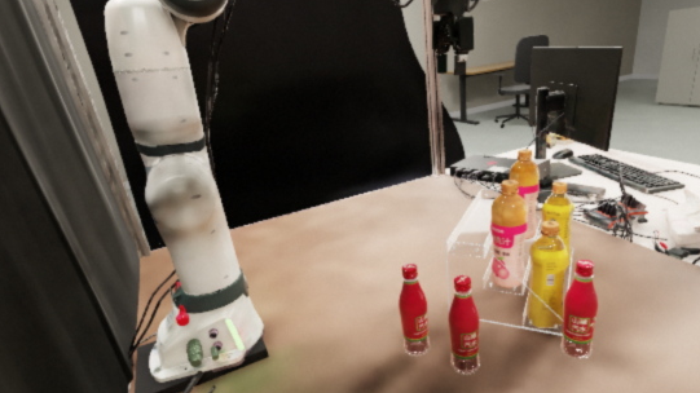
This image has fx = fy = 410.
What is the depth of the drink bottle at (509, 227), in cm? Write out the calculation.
Real span ≈ 15.0 cm
Opposite edges: (509, 192), (509, 268)
Apparent span = 268 − 192 = 76 px
Distance = focal length × real span / apparent span = 410 × 15.0 / 76 = 80.9 cm
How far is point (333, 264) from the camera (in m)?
1.152
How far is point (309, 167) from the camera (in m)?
1.570
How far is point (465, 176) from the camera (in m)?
1.649
